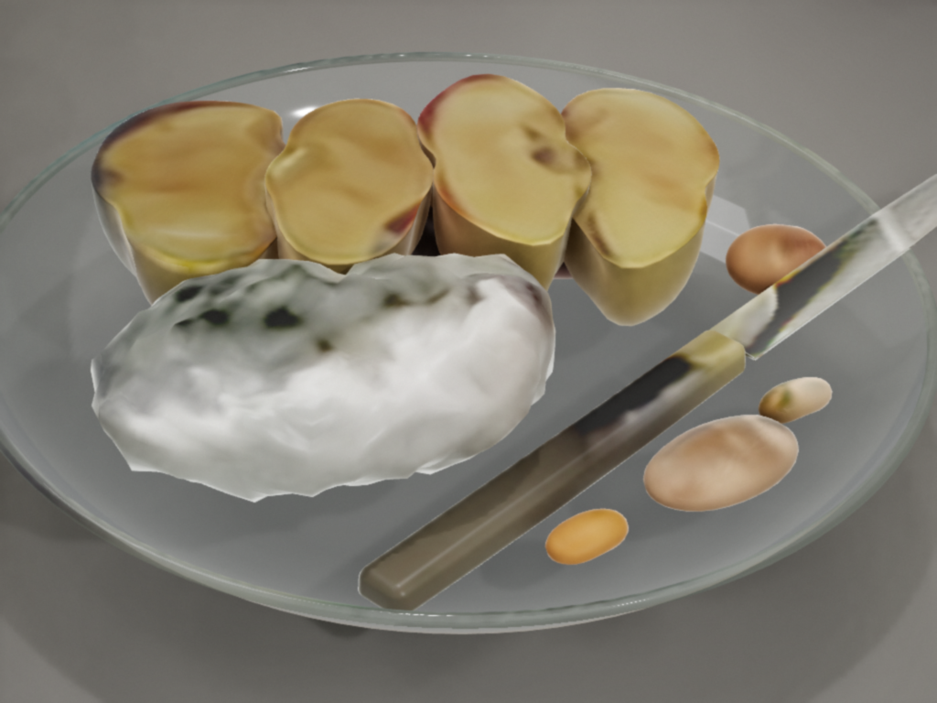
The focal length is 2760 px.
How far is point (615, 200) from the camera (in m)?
0.62
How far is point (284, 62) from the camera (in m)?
0.76
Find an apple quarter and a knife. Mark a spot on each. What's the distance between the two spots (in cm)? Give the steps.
Apple quarter: at (630, 229), depth ~ 61.1 cm
Knife: at (445, 546), depth ~ 55.7 cm
Gap across the image ~ 7.8 cm
Depth gap = 61.1 - 55.7 = 5.4 cm
Total distance = sqrt(gap across the image**2 + depth gap**2) = sqrt(7.8**2 + 5.4**2) = 9.5 cm
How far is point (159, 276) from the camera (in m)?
0.60
